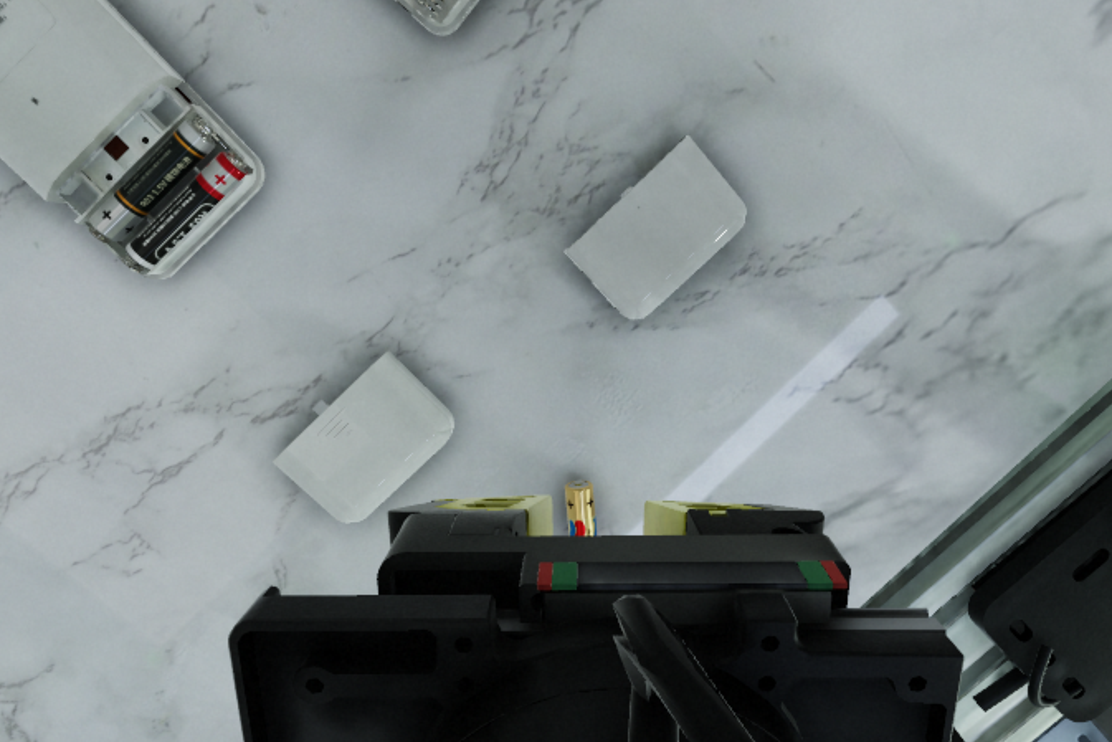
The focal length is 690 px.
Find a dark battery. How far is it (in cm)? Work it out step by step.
Pixel: (179, 214)
Opposite edges: (135, 262), (232, 165)
Apparent span = √((232 - 135)² + (262 - 165)²) = 137 px
Real span ≈ 4.3 cm
Distance from the camera = focal length × real span / apparent span = 690 × 4.3 / 137 = 21.7 cm
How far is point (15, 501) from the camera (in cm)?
24.2
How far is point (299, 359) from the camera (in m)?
0.237
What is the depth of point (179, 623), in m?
0.255
